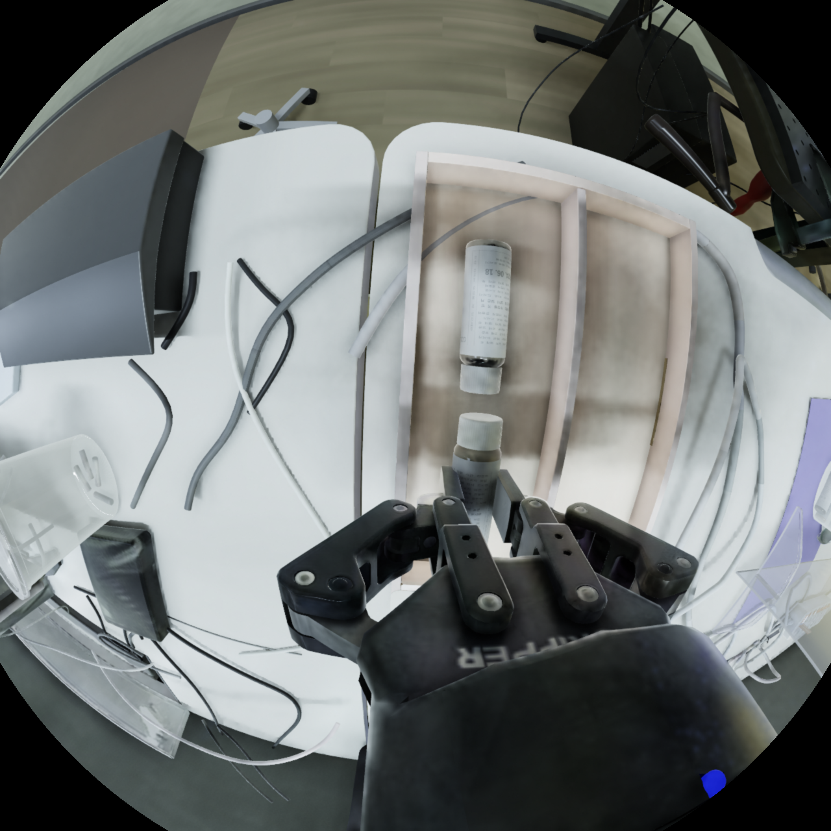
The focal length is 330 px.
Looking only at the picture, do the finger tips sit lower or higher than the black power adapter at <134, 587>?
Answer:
Higher.
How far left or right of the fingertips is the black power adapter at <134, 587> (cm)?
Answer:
Left 30.4 cm.
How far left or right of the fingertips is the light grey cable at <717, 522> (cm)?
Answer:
Right 24.7 cm.
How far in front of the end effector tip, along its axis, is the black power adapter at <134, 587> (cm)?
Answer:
Roughly 0.9 cm.
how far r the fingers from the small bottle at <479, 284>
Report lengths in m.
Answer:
Roughly 0.101 m.
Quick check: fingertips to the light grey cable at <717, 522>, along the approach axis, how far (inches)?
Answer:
Roughly 0.9 in.
